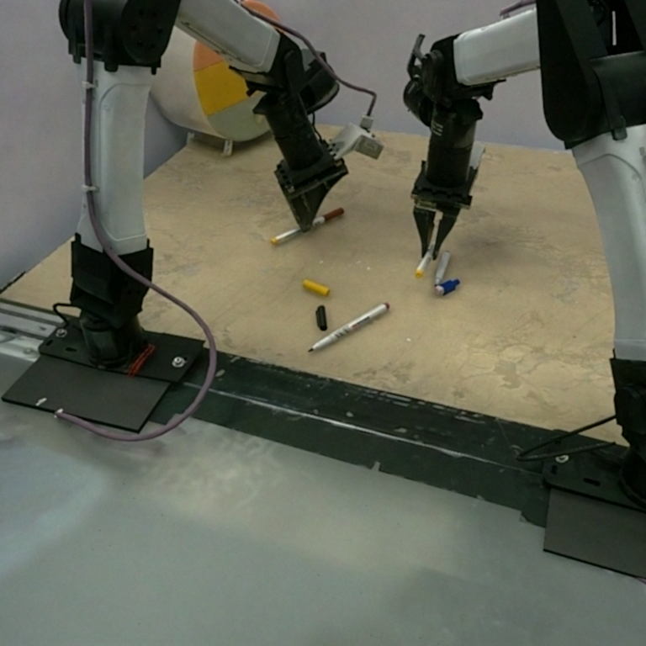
Q1. Distance of the white pen at 357,324 from the lens?
A1. 832 mm

Q2. how far between the white pen at 357,324 and the surface at 38,530
A2. 430 mm

Q3. What's the depth to the surface at 392,590?
A3. 555 mm

